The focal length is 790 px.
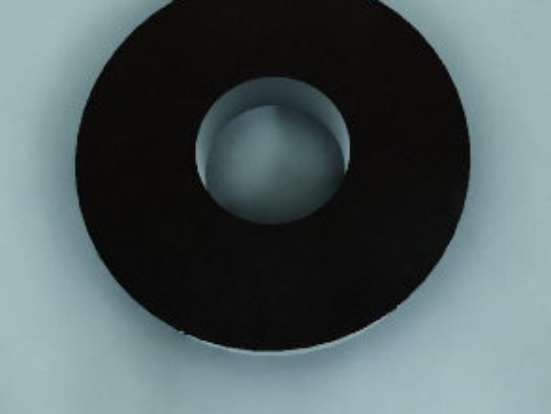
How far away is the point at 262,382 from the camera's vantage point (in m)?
0.166

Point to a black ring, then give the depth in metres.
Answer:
[356,238], 0.156 metres

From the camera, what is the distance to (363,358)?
167mm

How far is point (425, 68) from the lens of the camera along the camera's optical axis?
16.3 cm

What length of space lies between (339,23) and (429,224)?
0.047 meters

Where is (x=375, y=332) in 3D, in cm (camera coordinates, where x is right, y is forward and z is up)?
(2.1, 16.8, -2.6)

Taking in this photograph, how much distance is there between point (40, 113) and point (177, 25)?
0.132 ft

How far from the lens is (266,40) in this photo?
16.6 cm

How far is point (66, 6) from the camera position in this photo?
18.8 centimetres

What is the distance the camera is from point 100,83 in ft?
0.541

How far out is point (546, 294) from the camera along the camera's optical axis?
16.9 cm

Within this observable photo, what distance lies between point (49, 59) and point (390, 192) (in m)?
0.087

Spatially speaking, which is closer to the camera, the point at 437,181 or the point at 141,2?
the point at 437,181

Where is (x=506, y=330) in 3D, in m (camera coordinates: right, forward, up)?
(0.049, 0.167, -0.026)

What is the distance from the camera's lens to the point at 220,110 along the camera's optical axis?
0.169 m

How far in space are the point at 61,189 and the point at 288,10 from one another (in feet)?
0.212
